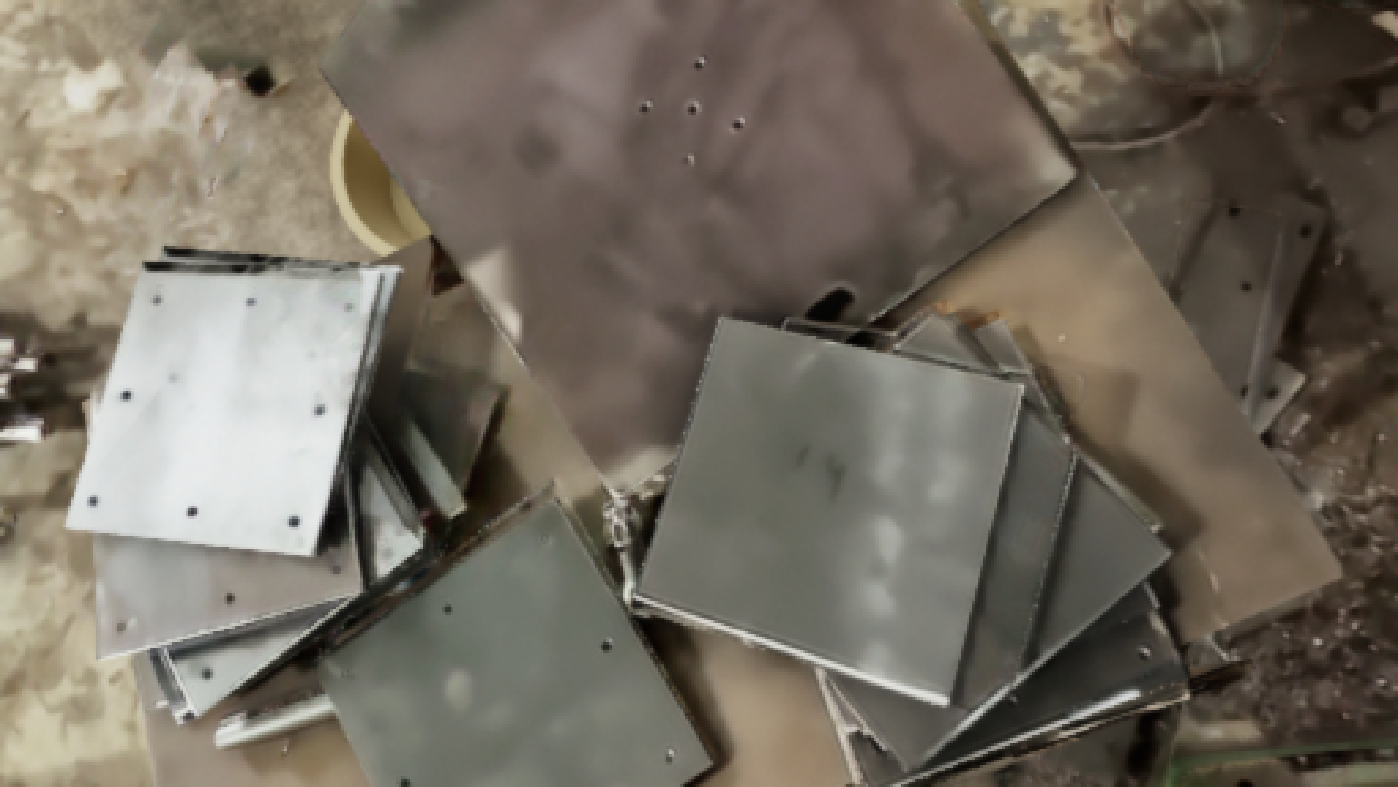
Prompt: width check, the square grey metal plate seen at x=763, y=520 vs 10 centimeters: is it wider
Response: yes

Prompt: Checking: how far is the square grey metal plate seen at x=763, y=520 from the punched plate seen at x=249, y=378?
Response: 23.1 centimeters

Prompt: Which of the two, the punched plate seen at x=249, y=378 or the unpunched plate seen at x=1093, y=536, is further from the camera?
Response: the punched plate

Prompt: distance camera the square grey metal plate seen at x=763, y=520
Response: 37.1 centimeters

